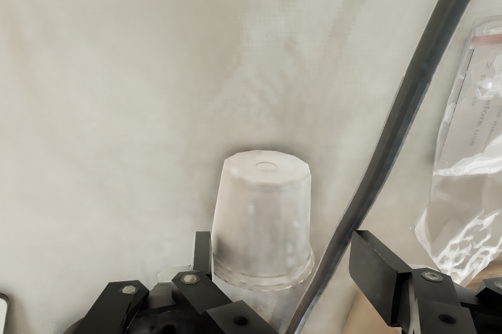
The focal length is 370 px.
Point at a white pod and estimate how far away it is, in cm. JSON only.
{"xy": [276, 192], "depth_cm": 13.8}
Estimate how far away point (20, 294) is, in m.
0.204
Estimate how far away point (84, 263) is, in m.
0.197
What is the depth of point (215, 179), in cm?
17.7
